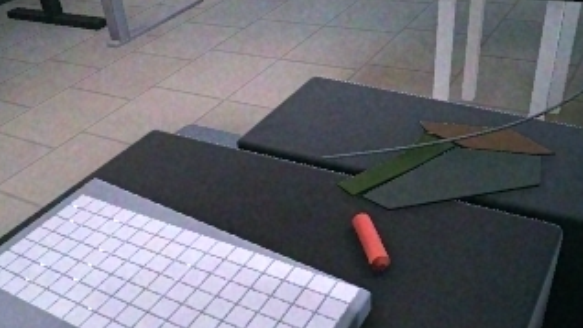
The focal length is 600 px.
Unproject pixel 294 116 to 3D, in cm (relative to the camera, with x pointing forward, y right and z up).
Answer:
(75.1, 0.3, 5.8)

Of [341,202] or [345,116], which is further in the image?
[345,116]

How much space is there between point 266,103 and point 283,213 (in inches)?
53.65

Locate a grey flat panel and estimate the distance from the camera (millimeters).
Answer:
(494, 176), 602 millimeters

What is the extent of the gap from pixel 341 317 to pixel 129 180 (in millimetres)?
322

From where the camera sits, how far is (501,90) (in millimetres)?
1859

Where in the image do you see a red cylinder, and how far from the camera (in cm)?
(380, 257), 49.7 cm

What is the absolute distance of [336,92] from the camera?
0.797m

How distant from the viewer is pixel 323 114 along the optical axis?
2.455ft

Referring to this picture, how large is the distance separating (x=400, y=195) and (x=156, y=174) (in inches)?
10.44

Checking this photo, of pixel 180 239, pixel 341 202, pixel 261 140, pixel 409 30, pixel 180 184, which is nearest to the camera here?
pixel 180 239

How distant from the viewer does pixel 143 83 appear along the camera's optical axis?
2.145 metres

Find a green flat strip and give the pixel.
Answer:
(376, 178)

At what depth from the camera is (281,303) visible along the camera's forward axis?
0.451 meters

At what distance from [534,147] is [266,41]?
183.3 centimetres

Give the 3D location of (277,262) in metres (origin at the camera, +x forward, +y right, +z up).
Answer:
(0.490, -0.011, -0.081)

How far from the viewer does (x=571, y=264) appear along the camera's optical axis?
0.569 m

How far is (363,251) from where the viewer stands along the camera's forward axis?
527 mm

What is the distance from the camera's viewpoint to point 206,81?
6.920 feet

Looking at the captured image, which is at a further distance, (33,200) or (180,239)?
(33,200)
